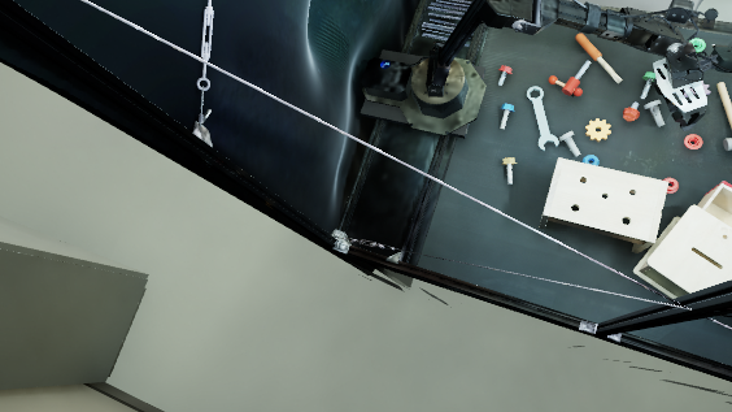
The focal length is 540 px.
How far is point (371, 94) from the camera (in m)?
1.37
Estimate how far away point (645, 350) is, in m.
1.10
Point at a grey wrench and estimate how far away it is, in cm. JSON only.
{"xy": [549, 138], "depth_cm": 126.0}
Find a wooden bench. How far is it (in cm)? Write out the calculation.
Location: (561, 190)
Endpoints: (597, 233), (613, 168)
Apparent size = sqrt((613 - 597)^2 + (233 - 168)^2) = 67 px
Physical size ≈ 13.5 cm
Distance from the camera = focal length * physical size / apparent size = 540 * 13.5 / 67 = 108.8 cm
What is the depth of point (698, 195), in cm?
115.3
